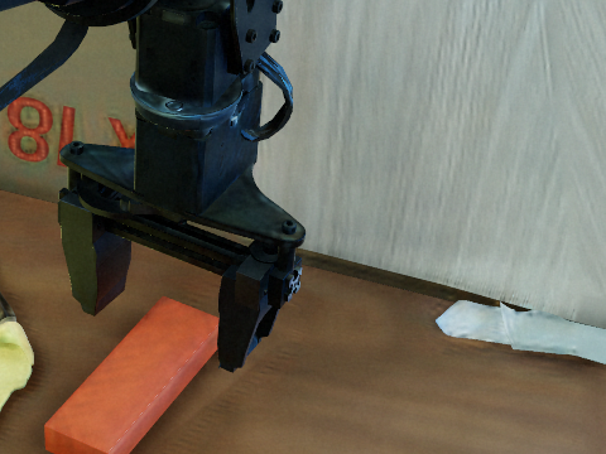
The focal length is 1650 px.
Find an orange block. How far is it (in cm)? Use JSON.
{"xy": [138, 380], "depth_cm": 62.9}
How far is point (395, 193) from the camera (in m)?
0.677
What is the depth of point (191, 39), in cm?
54.5
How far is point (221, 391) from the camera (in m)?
0.646
